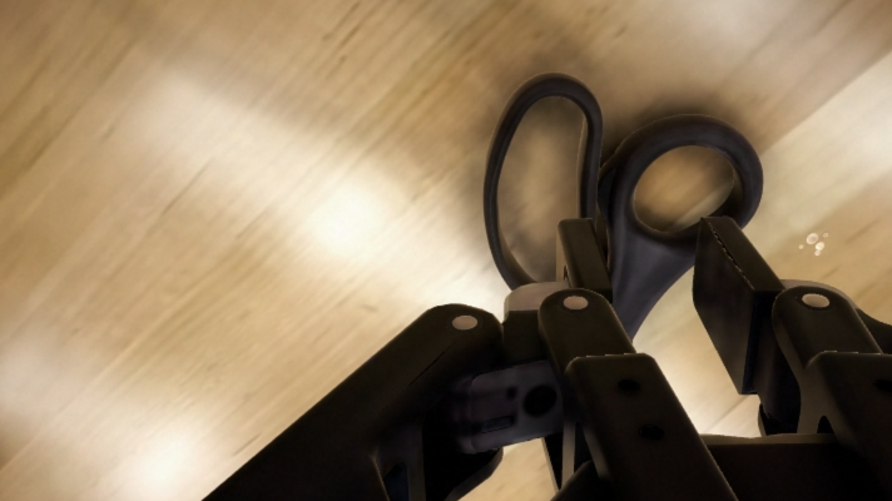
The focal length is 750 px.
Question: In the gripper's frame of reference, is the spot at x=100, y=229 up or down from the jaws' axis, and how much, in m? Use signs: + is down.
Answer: 0.011

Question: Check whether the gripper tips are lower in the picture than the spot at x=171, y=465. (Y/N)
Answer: N

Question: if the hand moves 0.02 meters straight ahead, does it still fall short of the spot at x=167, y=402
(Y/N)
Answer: Y

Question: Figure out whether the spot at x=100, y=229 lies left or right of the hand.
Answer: left

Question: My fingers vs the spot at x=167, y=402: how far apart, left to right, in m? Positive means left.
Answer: 0.133

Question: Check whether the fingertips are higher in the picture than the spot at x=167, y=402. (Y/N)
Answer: Y

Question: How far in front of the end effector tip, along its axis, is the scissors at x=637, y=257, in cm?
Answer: 2.7

